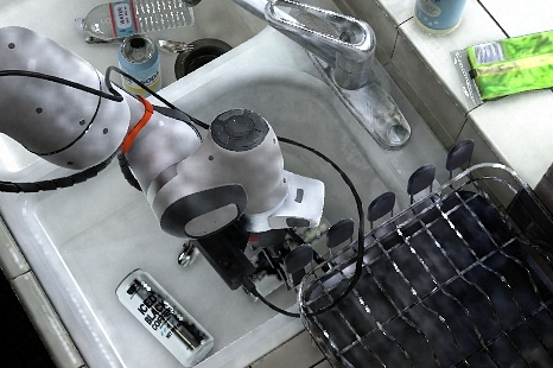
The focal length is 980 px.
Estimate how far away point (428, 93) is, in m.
1.321
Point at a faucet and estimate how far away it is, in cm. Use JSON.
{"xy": [364, 101], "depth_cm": 134.4}
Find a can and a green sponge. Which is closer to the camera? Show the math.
Can: pixel (132, 296), depth: about 142.2 cm
Green sponge: pixel (528, 55), depth: about 125.6 cm
Comparison: 125.6 < 142.2
Answer: green sponge
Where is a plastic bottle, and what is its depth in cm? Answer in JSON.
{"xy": [118, 21], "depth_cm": 164.1}
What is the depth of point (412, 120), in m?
1.347
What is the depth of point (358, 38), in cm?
126.7
